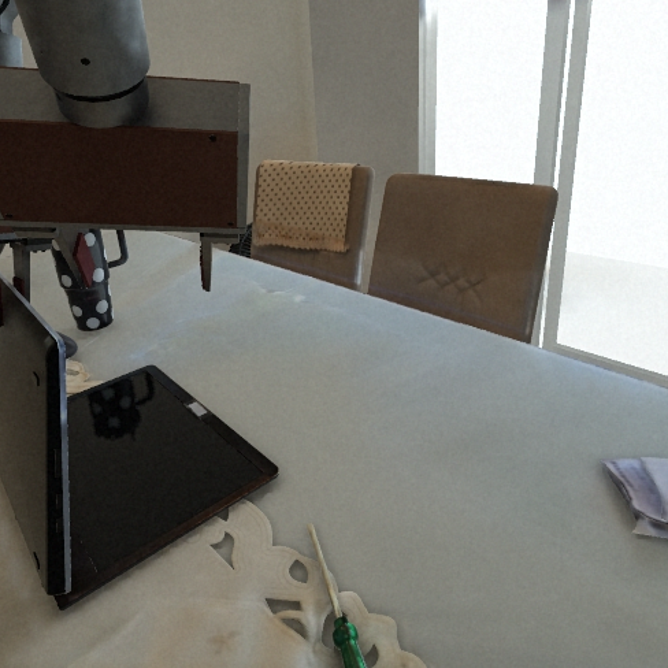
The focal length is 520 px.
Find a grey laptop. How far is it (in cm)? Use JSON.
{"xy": [134, 471], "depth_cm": 58.9}
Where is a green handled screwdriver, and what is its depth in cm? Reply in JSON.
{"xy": [347, 631], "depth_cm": 38.5}
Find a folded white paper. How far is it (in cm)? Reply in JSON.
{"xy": [657, 483], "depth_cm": 50.6}
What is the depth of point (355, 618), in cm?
41.2
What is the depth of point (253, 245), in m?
1.613
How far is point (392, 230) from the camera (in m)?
1.261
